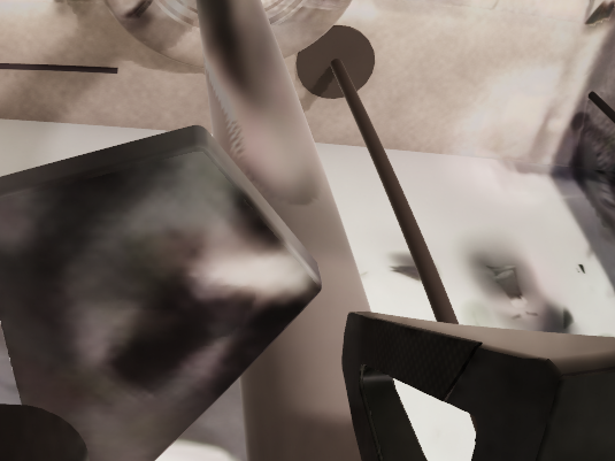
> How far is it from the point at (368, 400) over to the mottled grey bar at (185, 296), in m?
0.055
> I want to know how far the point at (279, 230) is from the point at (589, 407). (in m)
0.094
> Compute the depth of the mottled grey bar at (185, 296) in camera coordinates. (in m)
0.161
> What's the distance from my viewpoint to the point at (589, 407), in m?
0.070
